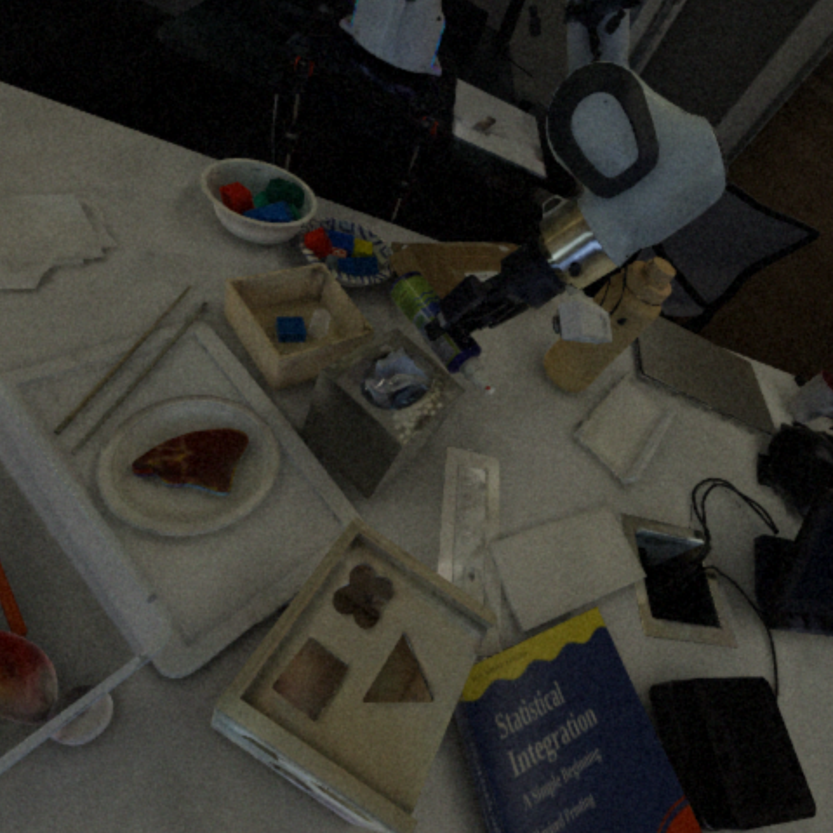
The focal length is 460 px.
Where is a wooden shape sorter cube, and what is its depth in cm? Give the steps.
Pixel: (386, 713)
Edge pixels: (278, 617), (444, 733)
Size in the image = sqrt((444 - 278)^2 + (733 - 617)^2) = 203 px
Real size ≈ 13.8 cm
Distance = focal length * real size / size in the image = 460 * 13.8 / 203 = 31.3 cm
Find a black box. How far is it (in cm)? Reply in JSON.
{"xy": [731, 757], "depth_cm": 45.6}
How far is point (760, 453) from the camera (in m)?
0.939
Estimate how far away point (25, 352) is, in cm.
46.9
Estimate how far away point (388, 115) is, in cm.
78.9
